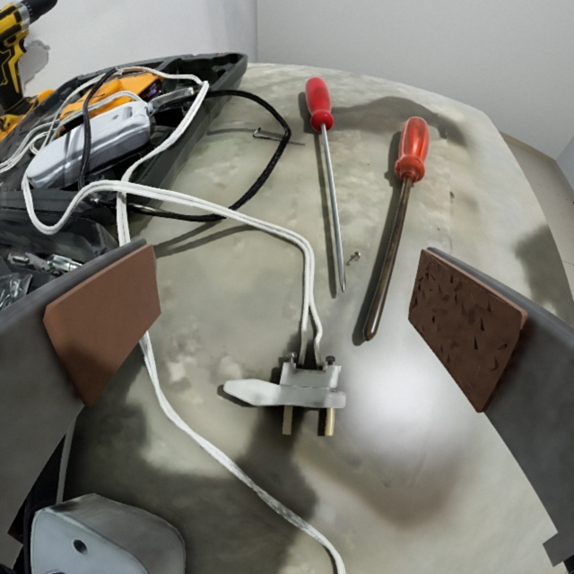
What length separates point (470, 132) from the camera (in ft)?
0.886

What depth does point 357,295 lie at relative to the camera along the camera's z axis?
0.163 metres

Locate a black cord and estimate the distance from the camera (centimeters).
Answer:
(277, 153), 21.3 centimeters

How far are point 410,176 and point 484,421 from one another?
180mm

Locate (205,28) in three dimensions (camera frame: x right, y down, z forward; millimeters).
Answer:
(-347, -1108, 821)

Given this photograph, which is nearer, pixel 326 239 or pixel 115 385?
pixel 115 385

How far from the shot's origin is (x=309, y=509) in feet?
0.361

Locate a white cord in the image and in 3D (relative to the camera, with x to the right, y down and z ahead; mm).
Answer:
[19, 154], at (-306, -151, 195)

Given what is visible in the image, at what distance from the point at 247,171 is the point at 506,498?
29.7 centimetres

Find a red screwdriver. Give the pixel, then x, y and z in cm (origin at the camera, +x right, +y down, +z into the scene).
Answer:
[318,114], at (2.8, -15.2, 21.8)

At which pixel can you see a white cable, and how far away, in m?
[122,230], 0.117 m

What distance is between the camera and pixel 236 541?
0.100 metres

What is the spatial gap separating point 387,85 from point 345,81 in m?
0.063

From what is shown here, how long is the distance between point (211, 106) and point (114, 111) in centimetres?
8.7

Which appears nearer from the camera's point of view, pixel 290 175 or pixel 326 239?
pixel 326 239

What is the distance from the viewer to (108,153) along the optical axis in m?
0.163

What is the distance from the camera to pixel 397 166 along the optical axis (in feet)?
0.652

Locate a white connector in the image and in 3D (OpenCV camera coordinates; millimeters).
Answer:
(308, 389), at (10, 48, 126)

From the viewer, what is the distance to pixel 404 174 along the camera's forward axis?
194 mm

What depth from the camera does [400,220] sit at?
17.3cm

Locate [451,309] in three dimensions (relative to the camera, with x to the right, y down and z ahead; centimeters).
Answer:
(4.3, 0.6, 6.5)

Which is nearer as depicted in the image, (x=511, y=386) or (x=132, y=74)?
(x=511, y=386)
